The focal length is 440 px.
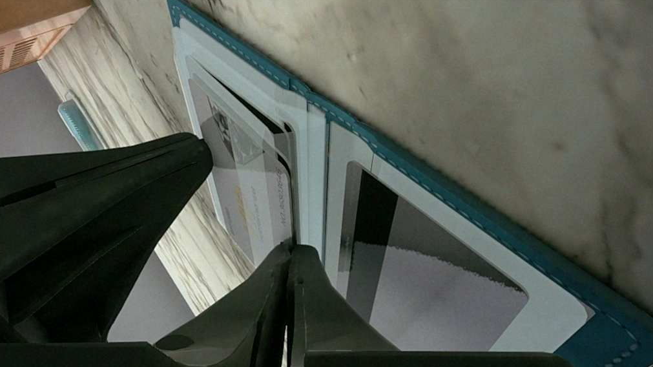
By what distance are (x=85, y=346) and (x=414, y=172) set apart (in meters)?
0.080

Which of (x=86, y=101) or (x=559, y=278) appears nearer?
(x=559, y=278)

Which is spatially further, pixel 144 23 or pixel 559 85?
pixel 144 23

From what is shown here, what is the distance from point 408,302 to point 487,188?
54 mm

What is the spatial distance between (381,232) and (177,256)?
0.428 metres

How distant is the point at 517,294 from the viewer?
0.094 meters

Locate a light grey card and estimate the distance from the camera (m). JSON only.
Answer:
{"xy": [232, 215], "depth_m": 0.180}

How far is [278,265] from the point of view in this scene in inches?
4.46

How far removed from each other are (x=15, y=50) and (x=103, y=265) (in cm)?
26.9

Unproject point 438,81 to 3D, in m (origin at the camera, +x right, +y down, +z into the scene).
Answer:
(0.022, -0.020, 0.088)

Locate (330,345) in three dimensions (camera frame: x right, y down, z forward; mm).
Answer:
(1, 26, 72)

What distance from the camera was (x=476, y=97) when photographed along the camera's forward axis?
83 millimetres

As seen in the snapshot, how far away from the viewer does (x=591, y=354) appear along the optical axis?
8.9cm

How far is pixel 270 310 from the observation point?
0.094 m

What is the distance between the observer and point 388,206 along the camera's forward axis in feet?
0.374

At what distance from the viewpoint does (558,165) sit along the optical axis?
78 mm

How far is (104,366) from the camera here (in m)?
0.032

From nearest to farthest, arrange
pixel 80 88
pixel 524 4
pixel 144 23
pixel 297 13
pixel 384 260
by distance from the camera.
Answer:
pixel 524 4 < pixel 297 13 < pixel 384 260 < pixel 144 23 < pixel 80 88
